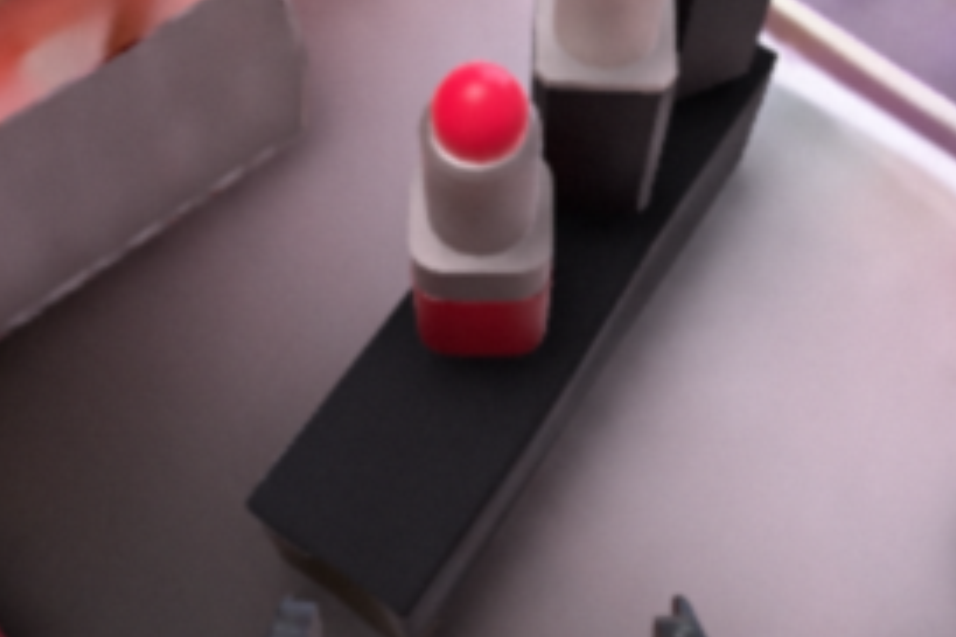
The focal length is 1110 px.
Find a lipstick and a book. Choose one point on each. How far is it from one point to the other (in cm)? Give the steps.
Lipstick: at (576, 36), depth ~ 15.5 cm
Book: at (197, 36), depth ~ 20.1 cm
Gap across the image ~ 6.5 cm
Depth gap = 20.1 - 15.5 = 4.6 cm
Total distance = sqrt(gap across the image**2 + depth gap**2) = sqrt(6.5**2 + 4.6**2) = 8.0 cm
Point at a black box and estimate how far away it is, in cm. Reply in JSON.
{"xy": [435, 432], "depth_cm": 17.2}
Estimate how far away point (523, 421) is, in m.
0.173
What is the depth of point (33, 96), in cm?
18.3
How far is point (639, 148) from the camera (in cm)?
17.1
